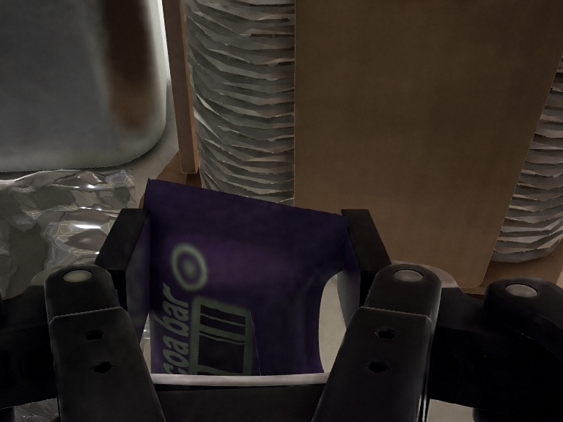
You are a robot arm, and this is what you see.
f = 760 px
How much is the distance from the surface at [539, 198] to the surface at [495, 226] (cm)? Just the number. 2.7
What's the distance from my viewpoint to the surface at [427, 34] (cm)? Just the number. 26.3
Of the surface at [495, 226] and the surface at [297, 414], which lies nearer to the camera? surface at [297, 414]
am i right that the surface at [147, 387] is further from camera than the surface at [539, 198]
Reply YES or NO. NO
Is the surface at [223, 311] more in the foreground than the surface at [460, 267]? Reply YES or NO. YES
